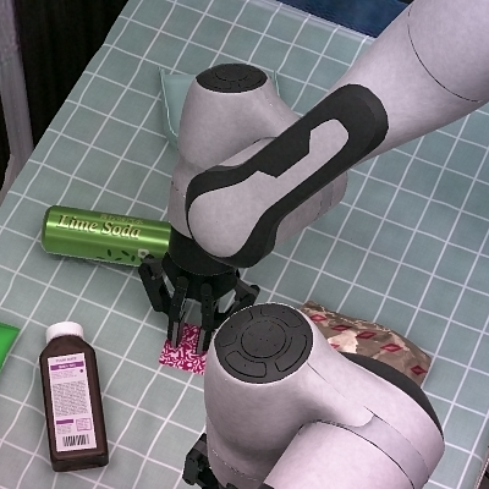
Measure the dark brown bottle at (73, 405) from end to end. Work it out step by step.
True span ~ 14.7 cm
Edge pixels: (65, 335), (81, 469)
Apparent span = sqrt((81 - 65)**2 + (469 - 335)**2) = 135 px
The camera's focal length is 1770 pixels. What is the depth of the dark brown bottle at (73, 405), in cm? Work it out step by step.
Depth = focal length * true span / apparent span = 1770 * 14.7 / 135 = 192.7 cm
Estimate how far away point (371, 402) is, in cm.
123.7
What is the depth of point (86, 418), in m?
1.861
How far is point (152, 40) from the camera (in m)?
2.167
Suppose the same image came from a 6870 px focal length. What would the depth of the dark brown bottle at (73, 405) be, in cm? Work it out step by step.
Depth = focal length * true span / apparent span = 6870 * 14.7 / 135 = 748.1 cm
